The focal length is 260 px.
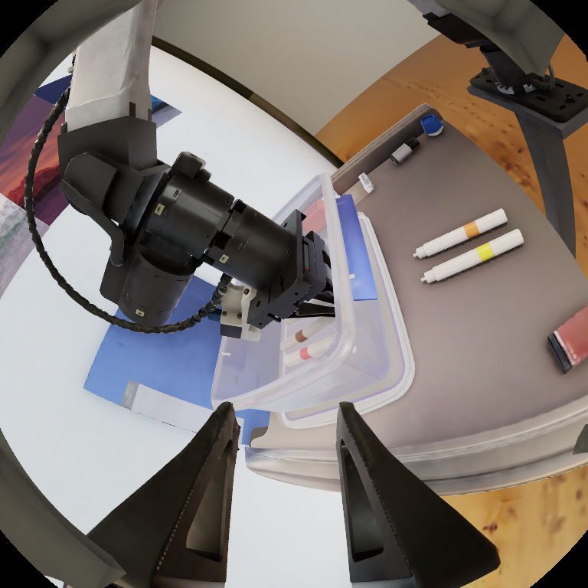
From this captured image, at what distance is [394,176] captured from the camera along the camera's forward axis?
335 millimetres

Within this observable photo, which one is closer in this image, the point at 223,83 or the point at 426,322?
the point at 426,322

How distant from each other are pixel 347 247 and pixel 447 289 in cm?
9.6

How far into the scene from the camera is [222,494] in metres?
0.07

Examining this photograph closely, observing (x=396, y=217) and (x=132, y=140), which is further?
(x=396, y=217)

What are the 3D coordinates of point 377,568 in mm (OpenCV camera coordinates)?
(20, 67, 35)

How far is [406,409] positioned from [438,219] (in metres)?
0.19

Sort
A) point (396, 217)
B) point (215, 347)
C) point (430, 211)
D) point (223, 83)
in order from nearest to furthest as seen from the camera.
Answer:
point (430, 211) → point (396, 217) → point (215, 347) → point (223, 83)

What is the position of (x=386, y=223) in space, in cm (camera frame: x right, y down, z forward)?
(11.7, -8.9, 30.6)

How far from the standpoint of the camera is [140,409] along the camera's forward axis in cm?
26.1

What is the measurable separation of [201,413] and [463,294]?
336 millimetres

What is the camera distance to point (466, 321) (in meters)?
0.17

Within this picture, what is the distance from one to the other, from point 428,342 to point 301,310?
0.12 m

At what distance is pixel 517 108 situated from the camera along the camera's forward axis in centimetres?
16.2

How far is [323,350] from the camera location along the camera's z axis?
0.26 meters

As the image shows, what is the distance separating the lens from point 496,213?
16.8 cm

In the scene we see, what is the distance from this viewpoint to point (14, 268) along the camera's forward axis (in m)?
0.21
